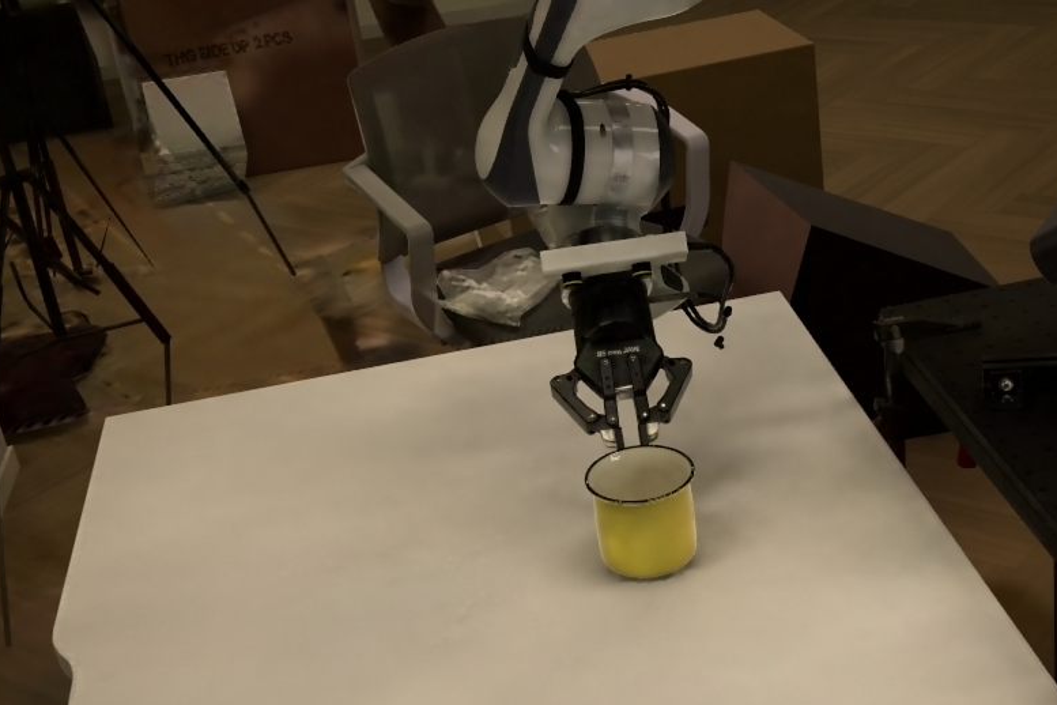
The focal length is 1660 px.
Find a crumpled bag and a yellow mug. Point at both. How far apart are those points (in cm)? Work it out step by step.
Crumpled bag: at (506, 272), depth ≈ 287.6 cm
Yellow mug: at (625, 478), depth ≈ 149.5 cm
Difference across the image ≈ 37.5 cm
Depth difference = 287.6 - 149.5 = 138.1 cm
Distance = sqrt(difference across the image^2 + depth difference^2) = sqrt(37.5^2 + 138.1^2) = 143.1 cm
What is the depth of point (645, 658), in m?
1.355
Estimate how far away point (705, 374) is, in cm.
180.8
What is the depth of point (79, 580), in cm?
158.9
